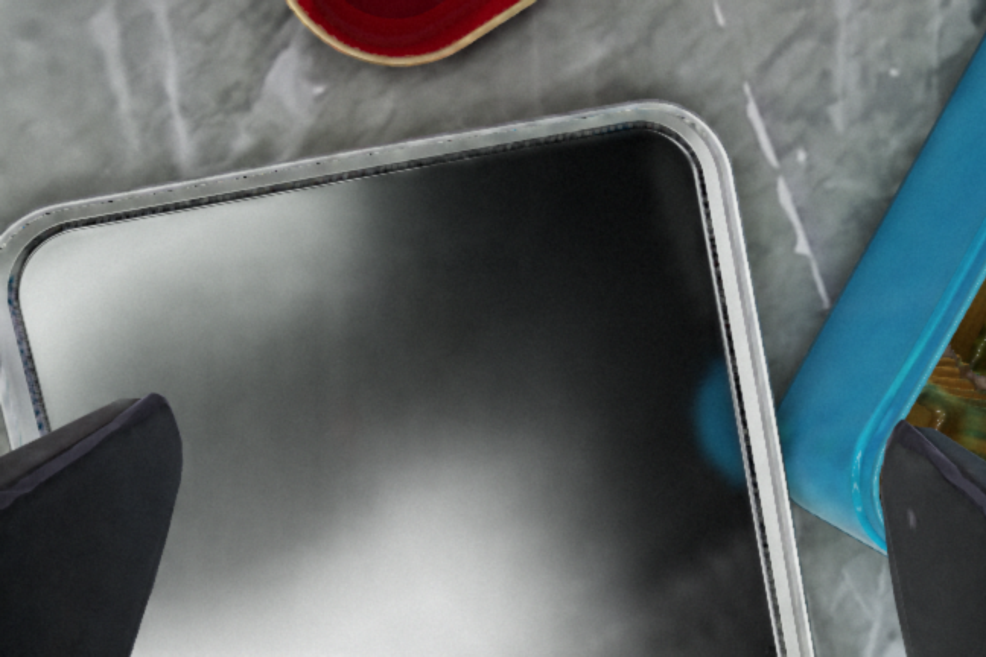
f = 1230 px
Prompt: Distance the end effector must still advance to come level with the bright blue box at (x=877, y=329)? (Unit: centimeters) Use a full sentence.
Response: The bright blue box at (x=877, y=329) lies ahead of the gripper tips, along the gripper axis, by 11.5 centimeters.

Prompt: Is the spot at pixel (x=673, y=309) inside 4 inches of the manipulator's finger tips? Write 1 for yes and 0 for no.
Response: 0

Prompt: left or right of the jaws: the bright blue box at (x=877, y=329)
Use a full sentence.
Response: In the photo, the bright blue box at (x=877, y=329) is found to the right of the gripper.

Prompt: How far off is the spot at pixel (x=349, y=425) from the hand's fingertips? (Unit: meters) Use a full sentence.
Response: The straight-line distance between the gripper tips and the spot at pixel (x=349, y=425) is 0.182 meters.

